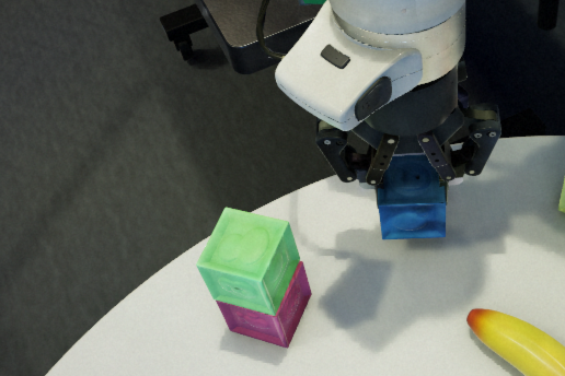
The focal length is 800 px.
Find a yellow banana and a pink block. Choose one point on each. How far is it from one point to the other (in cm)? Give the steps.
Yellow banana: at (519, 336), depth ≈ 60.3 cm
Pink block: at (293, 301), depth ≈ 64.7 cm
Gap across the image ≈ 17.4 cm
Depth gap = 64.7 - 60.3 = 4.4 cm
Straight-line distance = √(gap across the image² + depth gap²) = √(17.4² + 4.4²) = 17.9 cm
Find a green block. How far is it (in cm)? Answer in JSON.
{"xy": [237, 270], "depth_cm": 58.2}
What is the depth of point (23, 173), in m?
1.786
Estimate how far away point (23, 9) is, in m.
2.154
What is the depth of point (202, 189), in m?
1.707
